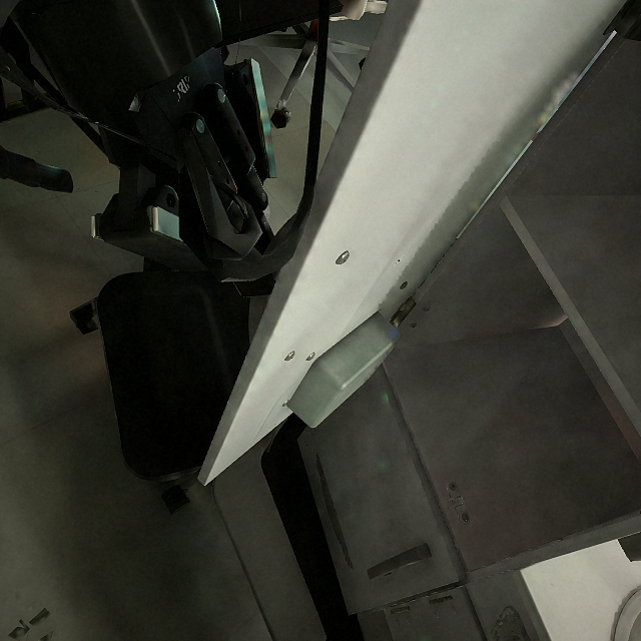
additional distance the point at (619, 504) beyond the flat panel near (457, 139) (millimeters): 341
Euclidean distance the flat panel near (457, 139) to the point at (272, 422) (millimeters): 310
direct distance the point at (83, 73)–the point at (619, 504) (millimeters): 647
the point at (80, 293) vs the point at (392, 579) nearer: point at (392, 579)
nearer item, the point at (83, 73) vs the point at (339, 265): point at (83, 73)
